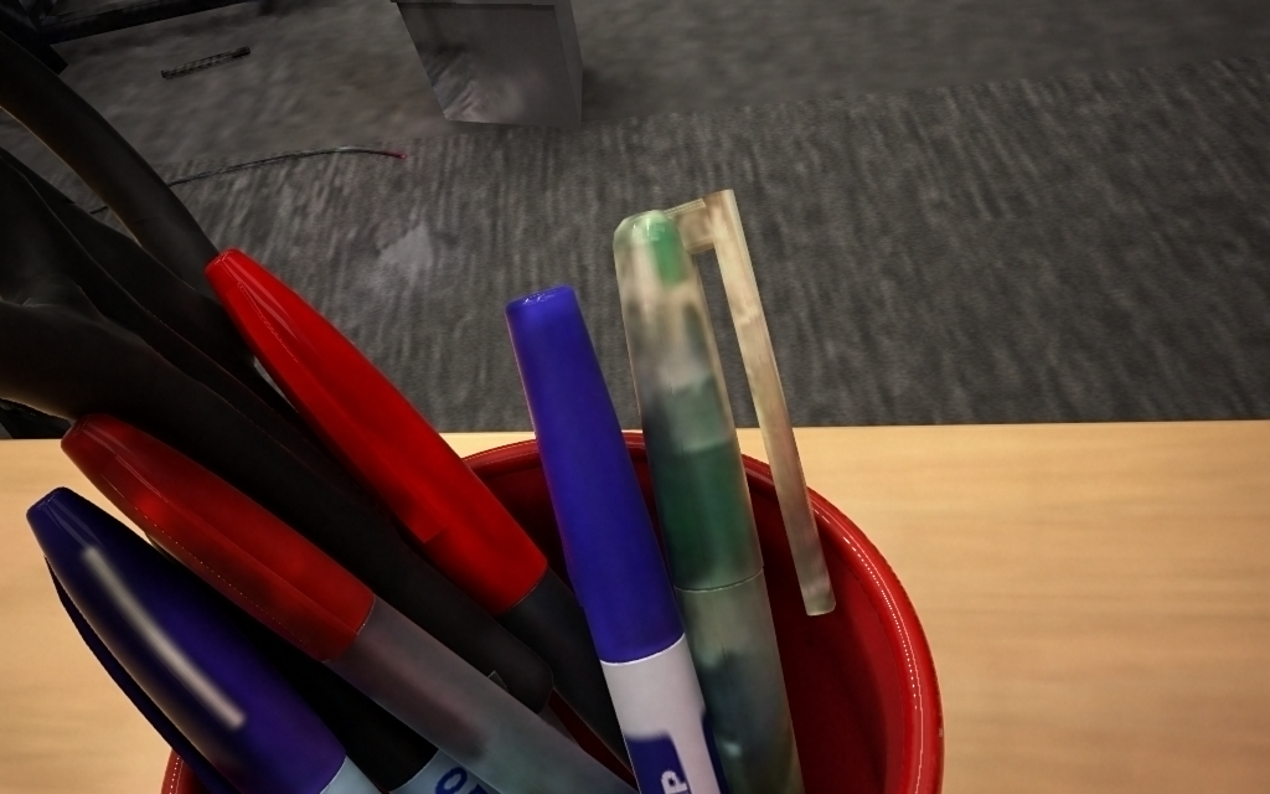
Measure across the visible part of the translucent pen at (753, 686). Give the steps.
Real span ≈ 1.0 cm
Edge pixels: (703, 696), (783, 681)
Span in pixels = sqrt((783 - 703)^2 + (696 - 681)^2) = 81 px
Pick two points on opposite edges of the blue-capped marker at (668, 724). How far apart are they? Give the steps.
Real span ≈ 1.1 cm
Edge pixels: (623, 738), (706, 713)
Span in pixels = sqrt((706 - 623)^2 + (738 - 713)^2) = 87 px
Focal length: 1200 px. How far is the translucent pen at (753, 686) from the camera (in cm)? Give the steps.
Depth = focal length * real span / span in pixels = 1200 * 1.0 / 81 = 14.8 cm
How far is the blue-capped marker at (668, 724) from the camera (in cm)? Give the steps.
Depth = focal length * real span / span in pixels = 1200 * 1.1 / 87 = 15.2 cm
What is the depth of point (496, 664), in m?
0.15
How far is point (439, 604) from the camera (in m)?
0.15
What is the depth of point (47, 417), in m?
1.47
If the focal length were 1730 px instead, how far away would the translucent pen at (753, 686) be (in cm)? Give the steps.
Depth = focal length * real span / span in pixels = 1730 * 1.0 / 81 = 21.4 cm
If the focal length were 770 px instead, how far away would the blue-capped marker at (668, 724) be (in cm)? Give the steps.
Depth = focal length * real span / span in pixels = 770 * 1.1 / 87 = 9.7 cm
